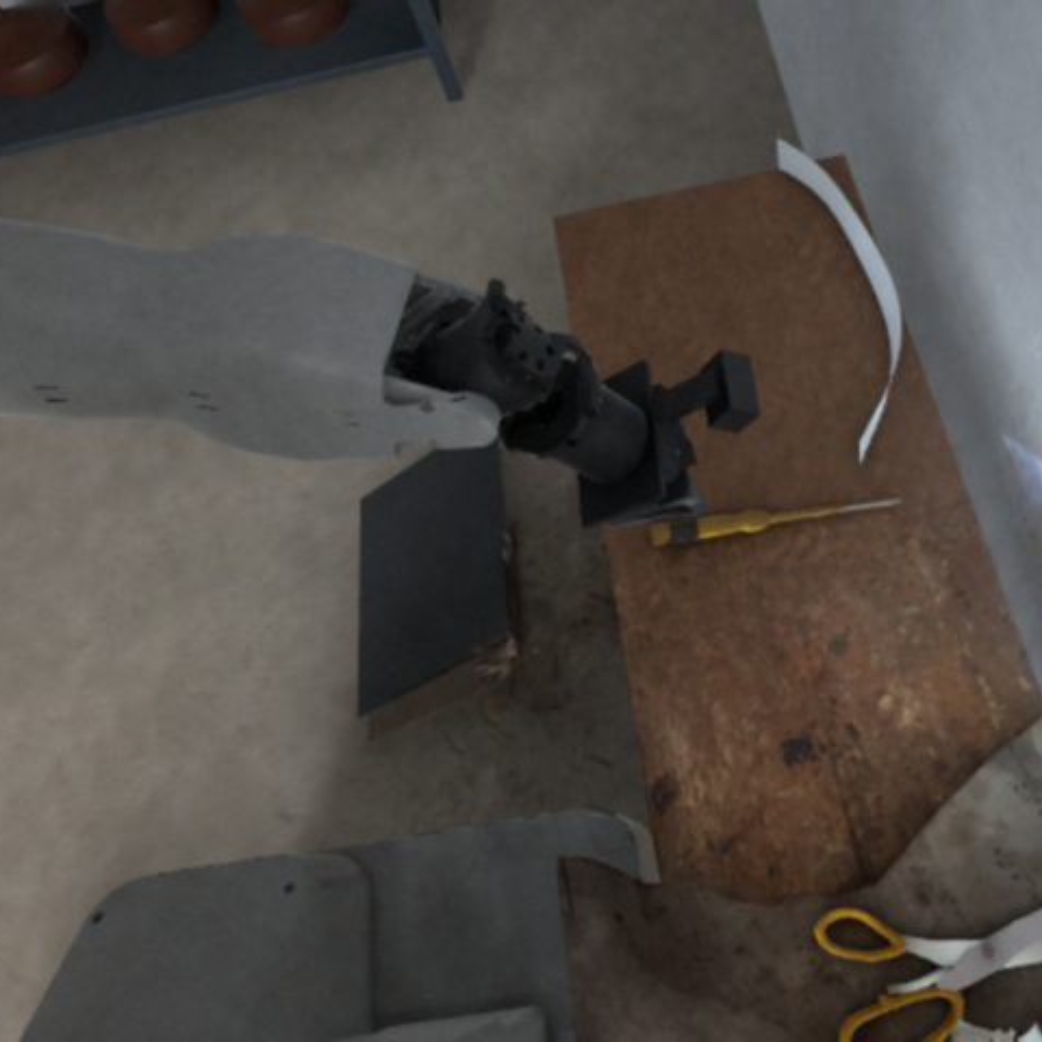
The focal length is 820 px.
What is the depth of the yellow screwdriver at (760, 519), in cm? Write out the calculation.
Real size ≈ 21.0 cm
Opposite edges: (651, 535), (900, 499)
Size in pixels = sqrt((900 - 651)^2 + (535 - 499)^2) = 252 px
Depth = focal length * real size / size in pixels = 820 * 21.0 / 252 = 68.3 cm
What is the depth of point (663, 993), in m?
0.573
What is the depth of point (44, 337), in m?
0.402
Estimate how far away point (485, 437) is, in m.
0.434
